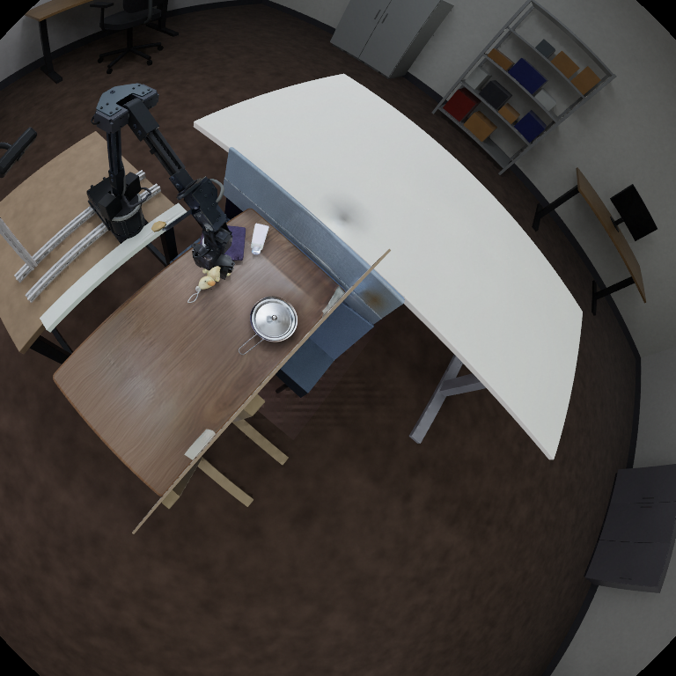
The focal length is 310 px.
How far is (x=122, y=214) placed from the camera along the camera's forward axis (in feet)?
1.734

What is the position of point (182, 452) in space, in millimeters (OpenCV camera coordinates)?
(-316, 234, 549)

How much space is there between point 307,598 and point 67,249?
63.91 inches

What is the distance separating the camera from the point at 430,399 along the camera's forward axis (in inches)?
63.03

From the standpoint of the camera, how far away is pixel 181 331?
0.615 m

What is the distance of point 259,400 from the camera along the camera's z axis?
505mm

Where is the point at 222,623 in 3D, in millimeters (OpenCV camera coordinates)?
(-521, 1285, 906)

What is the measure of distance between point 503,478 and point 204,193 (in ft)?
6.944

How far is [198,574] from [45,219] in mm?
1412

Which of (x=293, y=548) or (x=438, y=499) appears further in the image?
(x=438, y=499)

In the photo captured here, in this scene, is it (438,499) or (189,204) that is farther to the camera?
(438,499)

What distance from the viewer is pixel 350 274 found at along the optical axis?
29.34 inches

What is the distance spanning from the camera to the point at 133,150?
4.448 ft

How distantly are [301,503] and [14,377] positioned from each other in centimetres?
147.5

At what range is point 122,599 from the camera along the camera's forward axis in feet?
2.543

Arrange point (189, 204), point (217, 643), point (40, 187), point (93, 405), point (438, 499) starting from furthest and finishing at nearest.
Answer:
point (438, 499)
point (217, 643)
point (40, 187)
point (93, 405)
point (189, 204)

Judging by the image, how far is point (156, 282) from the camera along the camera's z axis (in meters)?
0.619
